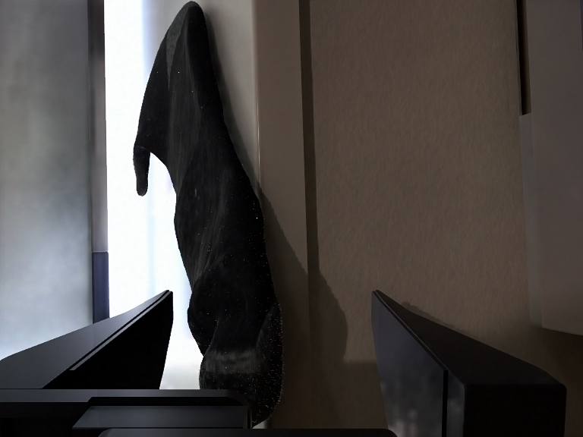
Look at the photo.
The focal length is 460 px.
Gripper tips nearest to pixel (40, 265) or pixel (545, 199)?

Pixel (545, 199).

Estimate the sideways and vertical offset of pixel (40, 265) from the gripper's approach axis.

Left by 25.7cm and down by 4.6cm.

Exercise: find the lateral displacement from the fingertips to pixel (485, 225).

Right by 11.2cm.

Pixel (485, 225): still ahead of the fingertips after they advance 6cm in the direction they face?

Yes.

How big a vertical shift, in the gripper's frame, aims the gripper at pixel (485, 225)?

Up by 2.1cm.

